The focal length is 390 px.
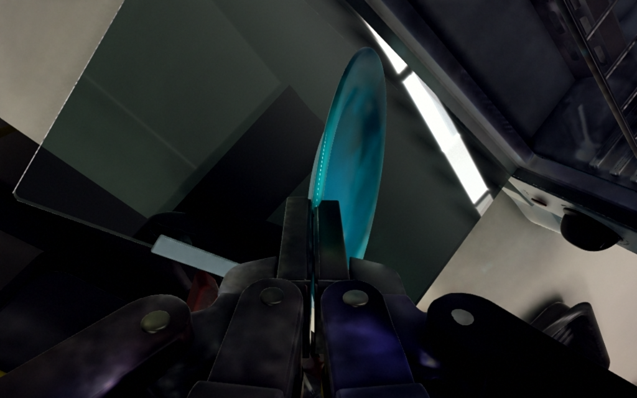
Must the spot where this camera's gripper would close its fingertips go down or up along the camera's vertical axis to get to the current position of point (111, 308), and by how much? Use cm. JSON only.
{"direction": "down", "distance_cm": 5.6}

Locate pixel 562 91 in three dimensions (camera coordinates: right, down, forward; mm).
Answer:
(164, -73, 260)

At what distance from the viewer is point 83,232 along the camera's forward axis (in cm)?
94.9

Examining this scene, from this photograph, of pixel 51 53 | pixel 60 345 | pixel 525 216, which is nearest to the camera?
pixel 60 345

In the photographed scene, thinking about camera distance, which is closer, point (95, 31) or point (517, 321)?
point (517, 321)

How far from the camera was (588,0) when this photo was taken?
211mm

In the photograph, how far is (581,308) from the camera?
0.439 metres

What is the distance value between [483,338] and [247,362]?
1.46 inches

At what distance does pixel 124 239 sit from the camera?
99.8cm

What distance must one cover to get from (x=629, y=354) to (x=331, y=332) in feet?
2.798

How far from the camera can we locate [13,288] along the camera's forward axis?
20.7cm

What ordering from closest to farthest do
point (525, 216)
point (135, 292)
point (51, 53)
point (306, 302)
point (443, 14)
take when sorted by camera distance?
point (306, 302), point (51, 53), point (443, 14), point (135, 292), point (525, 216)

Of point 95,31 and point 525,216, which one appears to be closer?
point 95,31

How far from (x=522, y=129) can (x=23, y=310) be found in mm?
318

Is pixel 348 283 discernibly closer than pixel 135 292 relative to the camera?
Yes

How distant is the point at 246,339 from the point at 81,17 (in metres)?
0.174

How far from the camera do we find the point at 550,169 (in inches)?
9.76

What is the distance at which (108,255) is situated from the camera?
0.961 meters

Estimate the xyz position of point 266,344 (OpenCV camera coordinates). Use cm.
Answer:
(-0.8, 2.3, 6.1)

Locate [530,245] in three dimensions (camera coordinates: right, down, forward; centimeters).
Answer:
(21.8, 4.8, 39.7)

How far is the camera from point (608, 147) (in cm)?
22.5

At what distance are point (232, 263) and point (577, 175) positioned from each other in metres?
0.210

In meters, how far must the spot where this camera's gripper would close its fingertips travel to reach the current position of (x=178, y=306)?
0.054

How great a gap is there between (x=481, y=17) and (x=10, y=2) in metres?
0.220

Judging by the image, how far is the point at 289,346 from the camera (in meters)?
0.060

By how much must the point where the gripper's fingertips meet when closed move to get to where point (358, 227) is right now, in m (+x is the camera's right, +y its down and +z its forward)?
(0.020, 0.004, 0.069)

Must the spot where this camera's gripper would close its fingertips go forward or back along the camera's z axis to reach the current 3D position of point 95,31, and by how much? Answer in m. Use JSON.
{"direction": "forward", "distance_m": 0.058}
